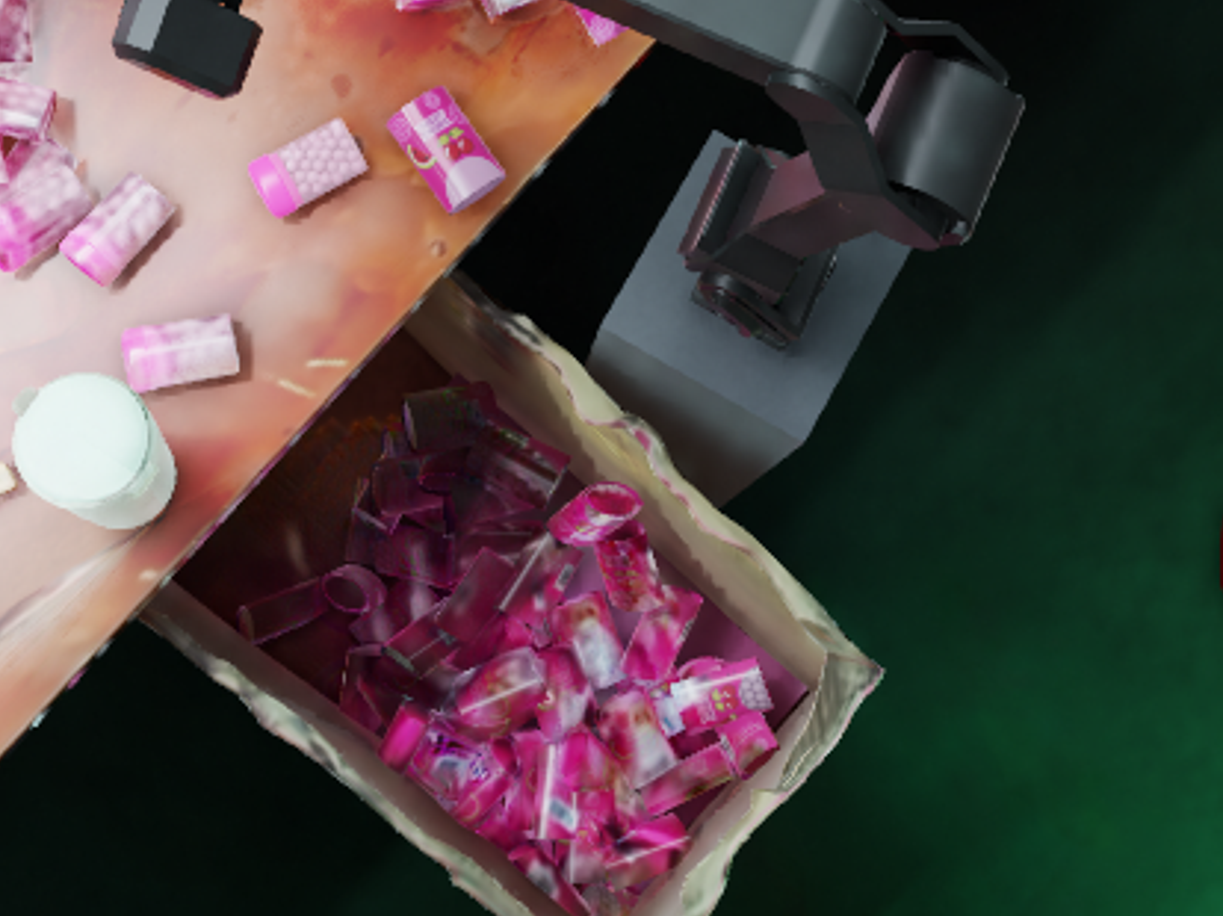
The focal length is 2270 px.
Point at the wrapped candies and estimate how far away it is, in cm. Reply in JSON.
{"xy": [488, 704], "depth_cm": 162.2}
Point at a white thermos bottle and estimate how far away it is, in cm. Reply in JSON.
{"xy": [98, 468], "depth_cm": 113.8}
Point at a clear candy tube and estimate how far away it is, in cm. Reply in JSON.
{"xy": [311, 163], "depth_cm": 133.0}
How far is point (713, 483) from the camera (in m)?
1.676
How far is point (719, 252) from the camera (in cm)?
120.2
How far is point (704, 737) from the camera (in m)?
1.680
